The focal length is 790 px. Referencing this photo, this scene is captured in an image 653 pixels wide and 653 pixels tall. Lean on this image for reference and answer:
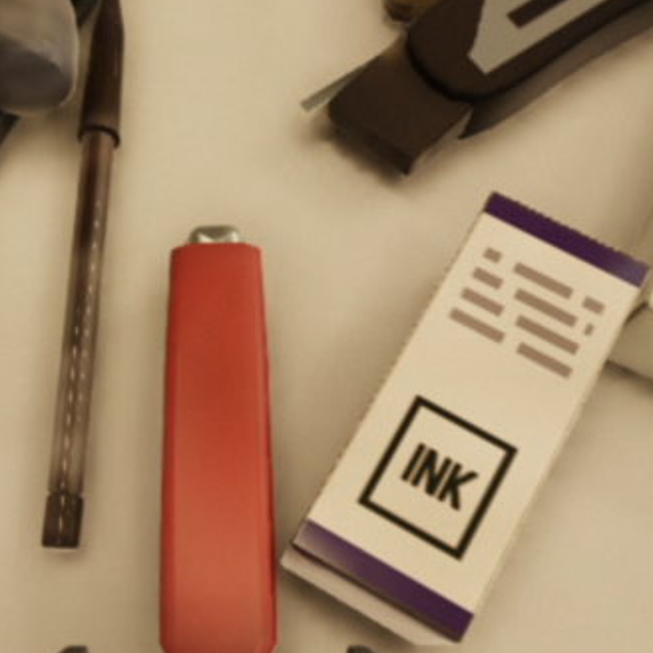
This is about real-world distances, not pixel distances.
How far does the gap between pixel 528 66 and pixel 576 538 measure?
4.27 inches

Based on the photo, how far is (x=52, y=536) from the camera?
6.15 inches

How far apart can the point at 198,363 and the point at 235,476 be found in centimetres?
2.5

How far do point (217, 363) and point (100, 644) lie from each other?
66 mm

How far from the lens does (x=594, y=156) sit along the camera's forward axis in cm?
21.6

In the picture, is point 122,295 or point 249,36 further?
point 249,36

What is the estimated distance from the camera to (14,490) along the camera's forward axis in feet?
0.549

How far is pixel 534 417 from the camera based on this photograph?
0.150 meters

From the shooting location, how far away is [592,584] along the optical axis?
6.83 inches

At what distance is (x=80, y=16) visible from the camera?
0.690 feet

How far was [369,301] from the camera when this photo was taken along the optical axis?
19.4 centimetres

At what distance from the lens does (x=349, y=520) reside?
0.138 meters

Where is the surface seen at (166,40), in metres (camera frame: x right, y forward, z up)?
(-0.043, 0.218, 0.075)

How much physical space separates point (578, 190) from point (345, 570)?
0.122 metres

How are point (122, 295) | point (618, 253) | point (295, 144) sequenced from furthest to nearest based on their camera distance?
point (295, 144) > point (122, 295) > point (618, 253)

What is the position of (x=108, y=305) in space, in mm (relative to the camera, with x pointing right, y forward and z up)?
(-53, 187, 5)
